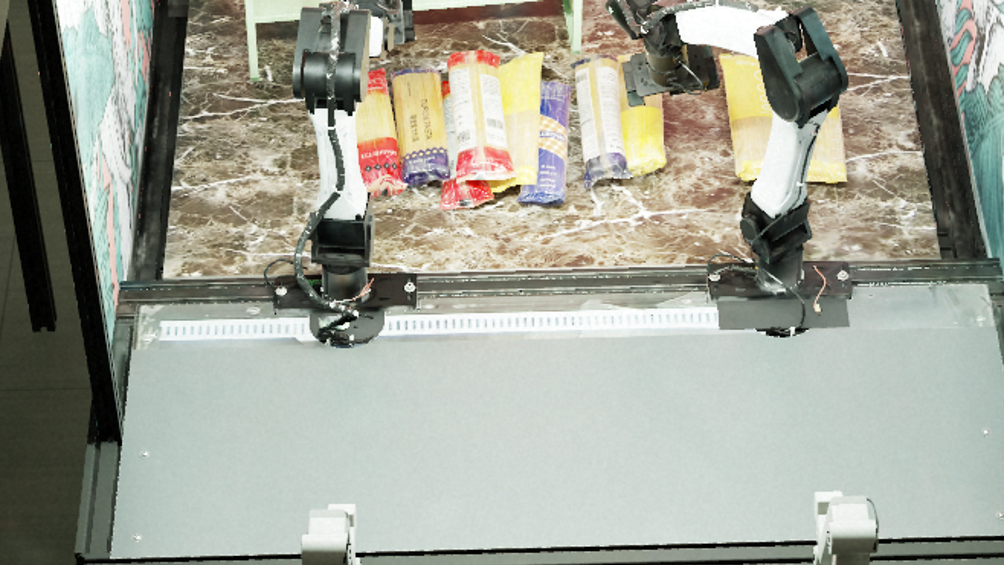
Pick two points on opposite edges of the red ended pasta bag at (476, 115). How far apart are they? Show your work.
Real size ≈ 7.4 cm
Edges: (453, 118), (503, 113)
Apparent size = sqrt((503 - 453)^2 + (118 - 113)^2) = 50 px
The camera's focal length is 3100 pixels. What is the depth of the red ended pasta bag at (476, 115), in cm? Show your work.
Distance = focal length * real size / apparent size = 3100 * 7.4 / 50 = 458.8 cm
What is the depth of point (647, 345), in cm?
424.2
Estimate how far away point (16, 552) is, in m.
5.017
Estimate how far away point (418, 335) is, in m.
4.265
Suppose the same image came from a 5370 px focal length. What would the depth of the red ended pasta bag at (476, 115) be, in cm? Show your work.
Distance = focal length * real size / apparent size = 5370 * 7.4 / 50 = 794.8 cm
